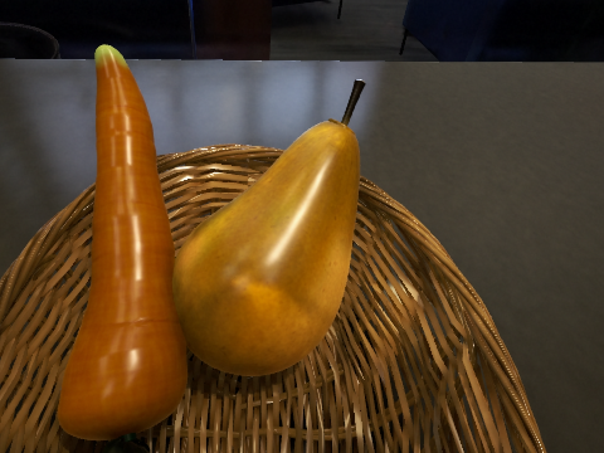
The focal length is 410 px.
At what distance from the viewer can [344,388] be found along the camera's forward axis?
0.167m

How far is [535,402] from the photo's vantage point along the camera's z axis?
0.585 feet

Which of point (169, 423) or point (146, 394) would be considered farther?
point (169, 423)

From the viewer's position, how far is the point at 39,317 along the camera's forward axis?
0.433 ft

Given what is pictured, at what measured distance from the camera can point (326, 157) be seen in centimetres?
14.8

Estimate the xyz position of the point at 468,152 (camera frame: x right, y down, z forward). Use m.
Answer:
(0.123, -0.055, 0.307)

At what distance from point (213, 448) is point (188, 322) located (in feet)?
0.159

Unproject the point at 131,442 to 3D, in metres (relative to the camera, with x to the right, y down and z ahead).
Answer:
(-0.052, 0.066, 0.123)

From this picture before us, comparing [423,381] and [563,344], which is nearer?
[423,381]

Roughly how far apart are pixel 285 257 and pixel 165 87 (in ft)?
0.851

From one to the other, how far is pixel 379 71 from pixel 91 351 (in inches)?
14.00

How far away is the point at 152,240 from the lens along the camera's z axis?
0.457 feet

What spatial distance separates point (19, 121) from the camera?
28.2 cm

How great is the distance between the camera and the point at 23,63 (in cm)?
34.0

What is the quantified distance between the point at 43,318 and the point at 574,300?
0.246m

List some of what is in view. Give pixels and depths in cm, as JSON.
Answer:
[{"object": "orange vegetable", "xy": [141, 331], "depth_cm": 12.4}, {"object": "yellow pear", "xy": [266, 267], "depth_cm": 13.0}, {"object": "wicker basket", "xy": [467, 310], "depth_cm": 13.4}]

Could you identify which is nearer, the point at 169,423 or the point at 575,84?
the point at 169,423

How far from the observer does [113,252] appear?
0.439ft
